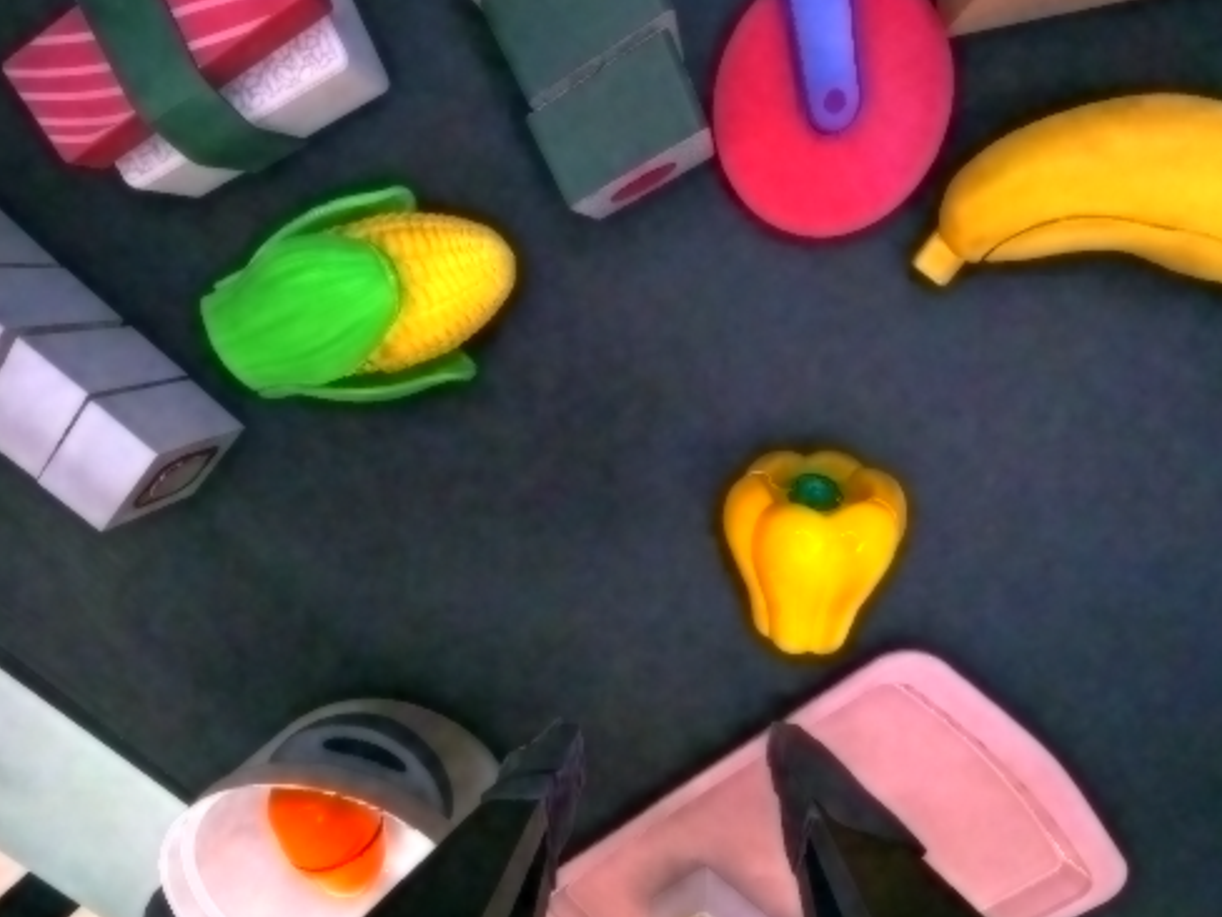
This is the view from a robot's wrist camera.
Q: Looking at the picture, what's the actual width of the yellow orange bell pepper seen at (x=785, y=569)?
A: Around 4.3 cm
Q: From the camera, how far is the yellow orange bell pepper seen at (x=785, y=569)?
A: Around 16.8 cm
